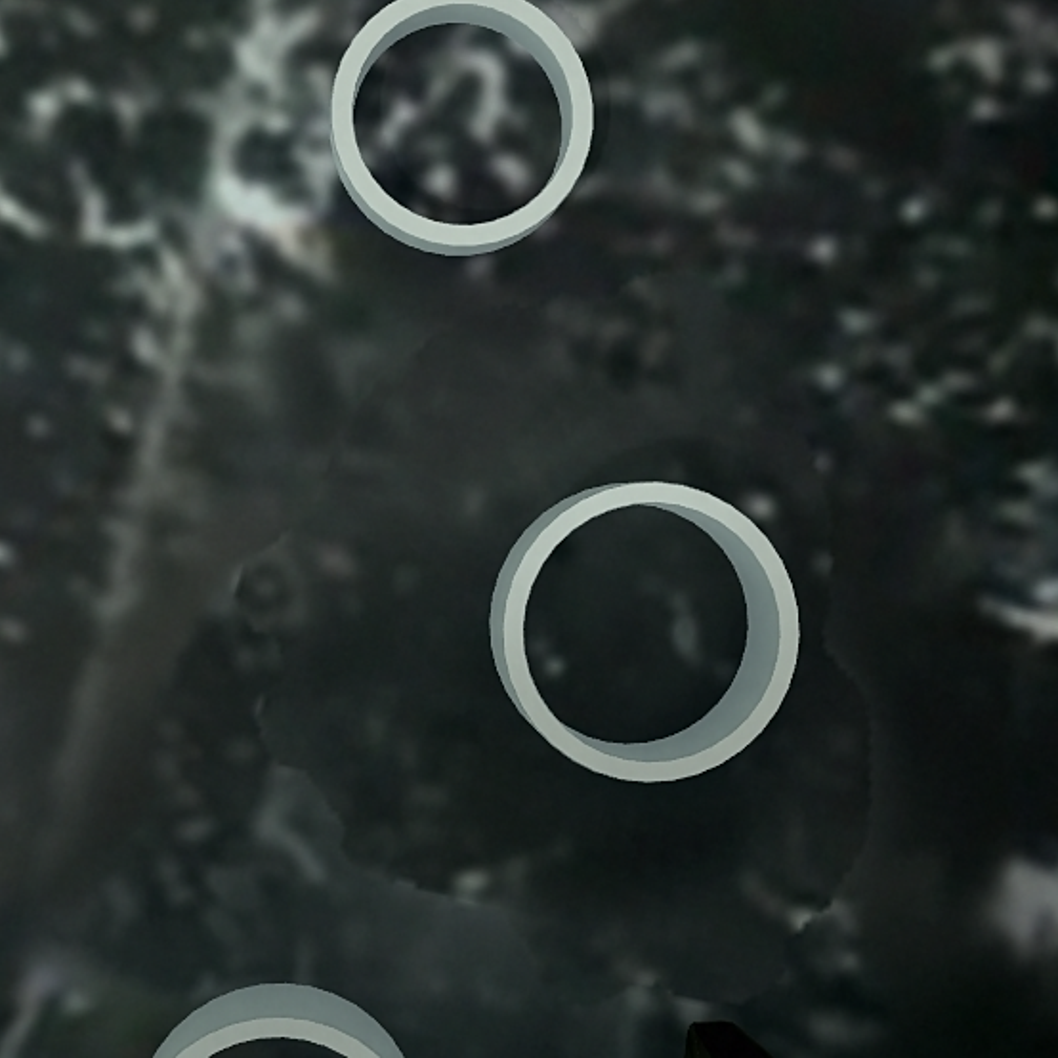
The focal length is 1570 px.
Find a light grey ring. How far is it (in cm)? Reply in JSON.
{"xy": [499, 232], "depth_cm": 10.9}
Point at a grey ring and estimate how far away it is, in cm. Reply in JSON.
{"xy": [285, 1003], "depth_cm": 10.7}
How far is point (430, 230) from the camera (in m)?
0.11
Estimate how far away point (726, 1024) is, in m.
0.10
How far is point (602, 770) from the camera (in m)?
0.11
